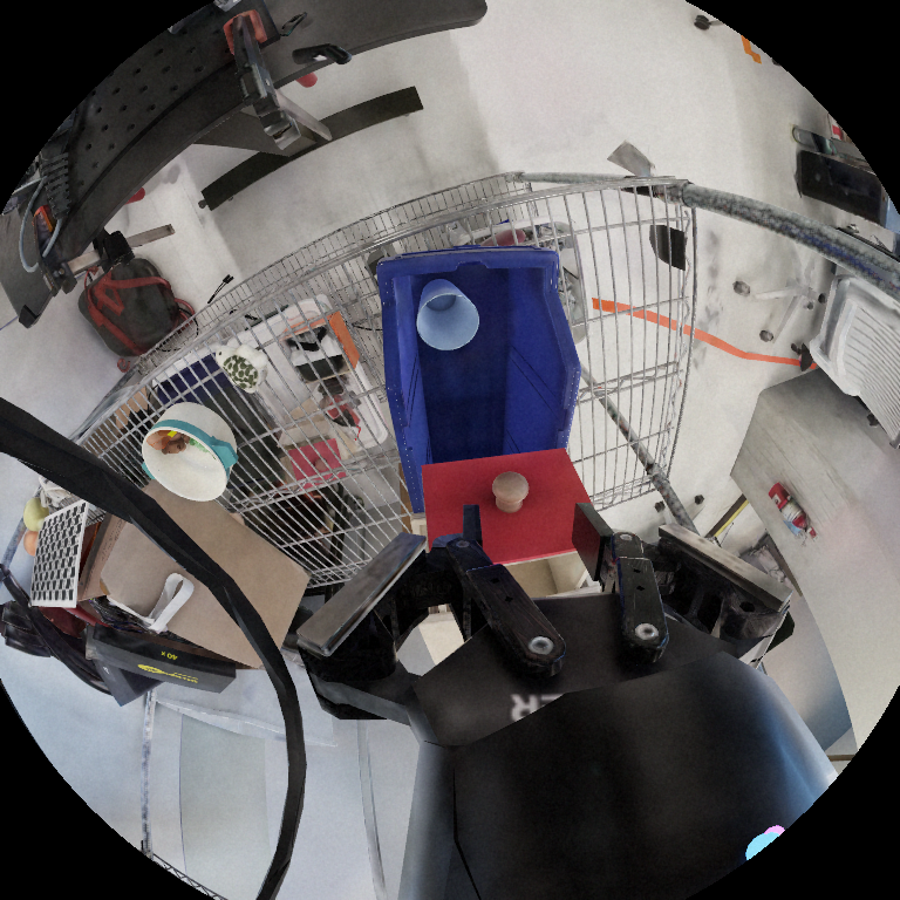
> Gripper needs to go left or right to reach point (491, 523)? Tell me briefly.
Going by the photo, left.
> camera view, up or down, to get the fingers pointed at point (203, 425)
Tell me briefly.
Looks like up.
> How far does the arm still need to advance before the fingertips are even with point (409, 335)? Tell me briefly.
Roughly 163mm ahead of the tips.
